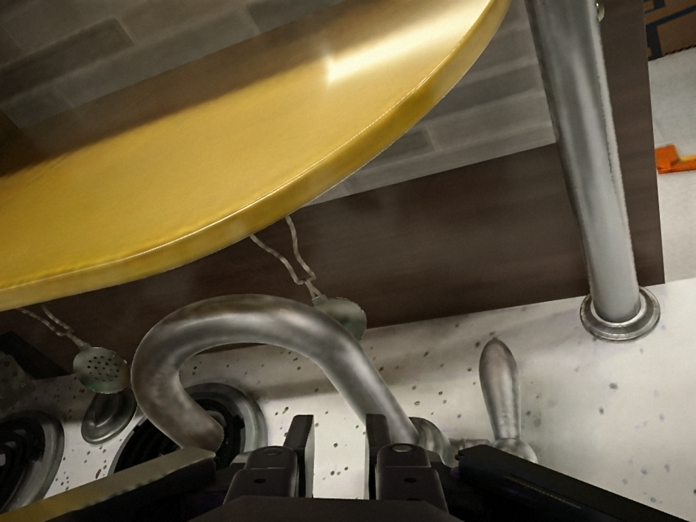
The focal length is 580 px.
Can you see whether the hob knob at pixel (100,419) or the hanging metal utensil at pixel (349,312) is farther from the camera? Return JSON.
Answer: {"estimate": "hob knob"}
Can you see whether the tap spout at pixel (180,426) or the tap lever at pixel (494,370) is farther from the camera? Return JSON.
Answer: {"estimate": "tap lever"}
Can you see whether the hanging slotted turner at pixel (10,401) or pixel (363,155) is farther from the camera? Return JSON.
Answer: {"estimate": "hanging slotted turner at pixel (10,401)"}
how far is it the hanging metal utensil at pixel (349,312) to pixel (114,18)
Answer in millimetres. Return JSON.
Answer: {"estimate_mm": 199}
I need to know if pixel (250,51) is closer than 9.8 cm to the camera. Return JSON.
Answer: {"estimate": false}
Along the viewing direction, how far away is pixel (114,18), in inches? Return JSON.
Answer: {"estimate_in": 10.2}
